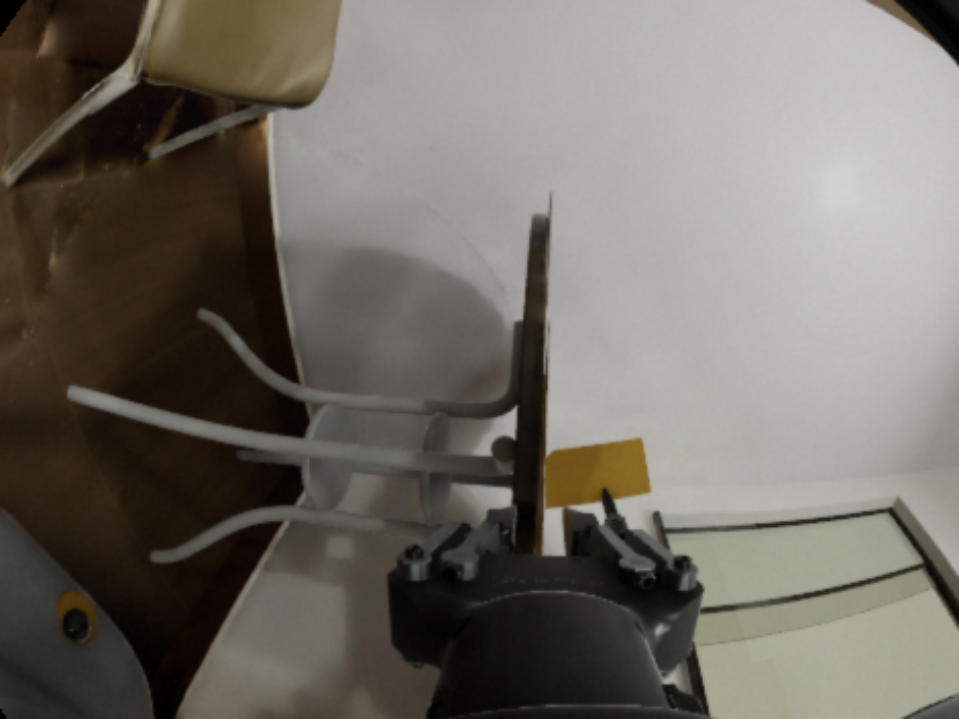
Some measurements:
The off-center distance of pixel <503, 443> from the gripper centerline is 3 cm left.
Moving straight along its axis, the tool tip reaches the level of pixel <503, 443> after 18 cm.
